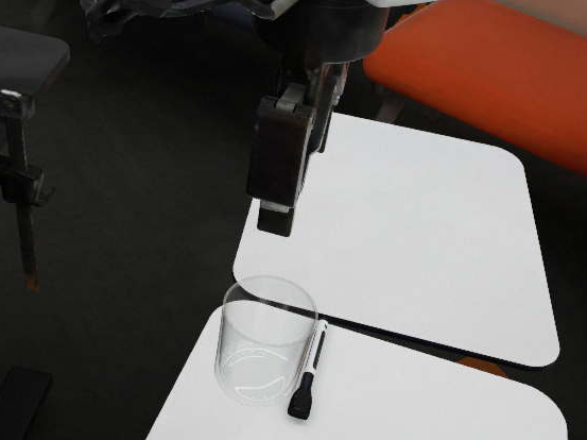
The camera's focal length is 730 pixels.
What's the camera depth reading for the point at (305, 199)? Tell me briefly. Measured from the camera, the point at (305, 199) is 893 millimeters away.
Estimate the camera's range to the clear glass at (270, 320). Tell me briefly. The clear glass at (270, 320) lies at roughly 681 millimeters from the camera.
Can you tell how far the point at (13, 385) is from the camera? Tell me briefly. The point at (13, 385) lies at roughly 1253 millimeters from the camera.
